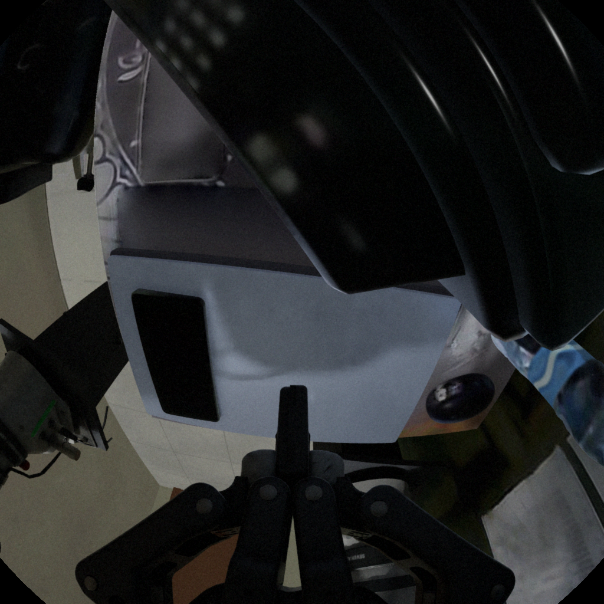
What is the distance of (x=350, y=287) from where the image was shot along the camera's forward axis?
0.362 ft

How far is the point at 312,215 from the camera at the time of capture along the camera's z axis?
95mm

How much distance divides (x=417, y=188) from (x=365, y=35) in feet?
0.142

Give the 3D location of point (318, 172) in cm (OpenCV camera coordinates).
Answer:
(0.5, -4.1, 8.0)

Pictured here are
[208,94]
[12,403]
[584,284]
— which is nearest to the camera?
[584,284]

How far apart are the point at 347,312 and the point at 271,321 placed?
0.212ft

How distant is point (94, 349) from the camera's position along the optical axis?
1.303ft

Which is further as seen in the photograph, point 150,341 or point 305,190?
point 150,341

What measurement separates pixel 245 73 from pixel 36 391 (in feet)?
1.553

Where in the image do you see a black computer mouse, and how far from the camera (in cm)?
(458, 400), 25.9 cm

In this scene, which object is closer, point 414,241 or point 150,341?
point 414,241

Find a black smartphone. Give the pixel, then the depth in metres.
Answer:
(183, 376), 0.251 metres

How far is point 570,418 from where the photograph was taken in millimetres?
121

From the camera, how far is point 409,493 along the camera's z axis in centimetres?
37.6

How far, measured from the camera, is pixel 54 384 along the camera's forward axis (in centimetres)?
29.4

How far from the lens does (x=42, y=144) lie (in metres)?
0.348

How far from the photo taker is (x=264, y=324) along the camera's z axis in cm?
23.0

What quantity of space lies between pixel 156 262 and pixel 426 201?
208 millimetres

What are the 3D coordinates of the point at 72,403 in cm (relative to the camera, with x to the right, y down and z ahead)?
(-38.5, 17.1, 32.1)
